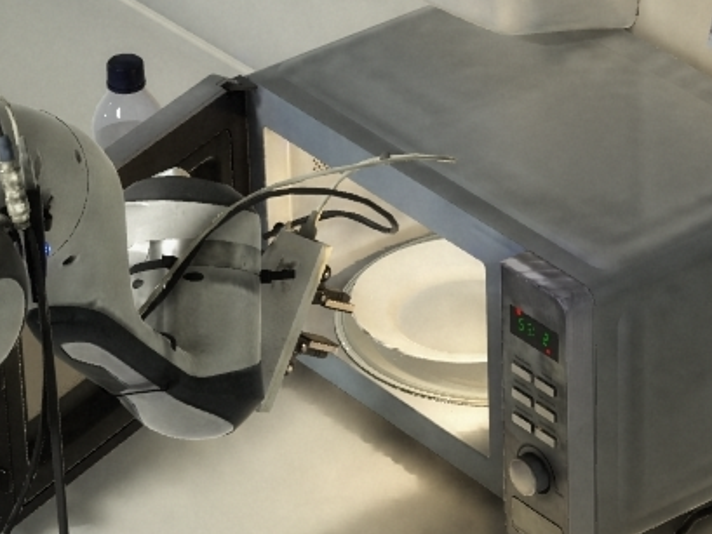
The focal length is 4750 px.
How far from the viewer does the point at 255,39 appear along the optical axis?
421.5 cm

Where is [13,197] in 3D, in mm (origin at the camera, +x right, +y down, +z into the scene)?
(-217, -44, 3008)

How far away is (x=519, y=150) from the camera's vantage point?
141.40 inches

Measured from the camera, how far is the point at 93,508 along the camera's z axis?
11.964ft

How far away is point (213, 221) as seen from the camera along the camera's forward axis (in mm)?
3317

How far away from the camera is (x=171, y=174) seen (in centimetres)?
349.9

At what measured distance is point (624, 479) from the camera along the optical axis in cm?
351.5

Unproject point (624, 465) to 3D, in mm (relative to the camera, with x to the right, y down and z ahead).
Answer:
(198, 147, 3509)

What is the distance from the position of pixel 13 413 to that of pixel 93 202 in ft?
1.522

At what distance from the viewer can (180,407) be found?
330.8 cm

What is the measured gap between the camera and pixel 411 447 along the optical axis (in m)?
3.706

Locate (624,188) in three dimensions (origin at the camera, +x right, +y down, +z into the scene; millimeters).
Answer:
(200, -58, 3537)

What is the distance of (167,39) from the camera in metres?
4.301
